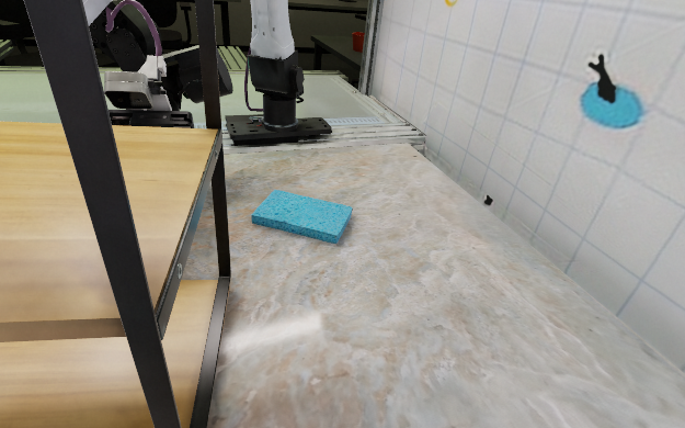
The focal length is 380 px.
Of point x=613, y=270 and point x=63, y=193, the camera is closer to point x=63, y=193.
The difference in camera distance, the blue cleaning sponge located at x=333, y=222 minus point x=285, y=340, is 14.8 centimetres.
From where the picture was taken, point x=419, y=403 is about 32.2 centimetres away.
In this image, the depth of point x=125, y=393 is roughly 29.4 centimetres.
In camera coordinates, point x=600, y=7 has a depth of 46.7 centimetres.
Along the camera's viewing axis, point x=145, y=414 is 28.2 centimetres out.
